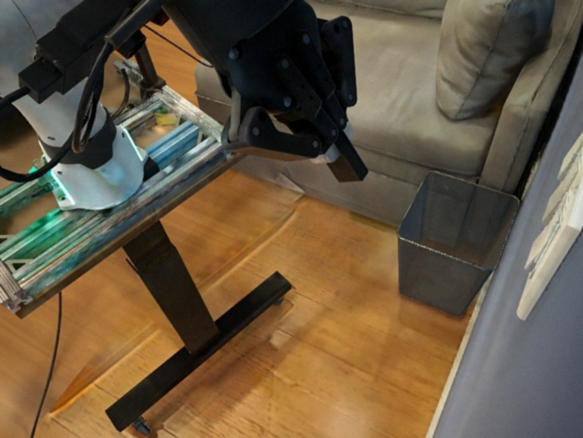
The trash bin seen at (x=465, y=253) appears at a camera distance of 1.60 metres.
Seen from the camera, pixel (x=462, y=6) lies further off than pixel (x=307, y=112) by about 1.00 metres.
The estimated depth of the light switch rocker seen at (x=554, y=201) from the camera is 0.36 metres.
From where the picture was taken, pixel (x=121, y=10) is about 0.30 metres away.
The vector from pixel (x=121, y=10) to pixel (x=308, y=137) has a length of 0.14 metres.
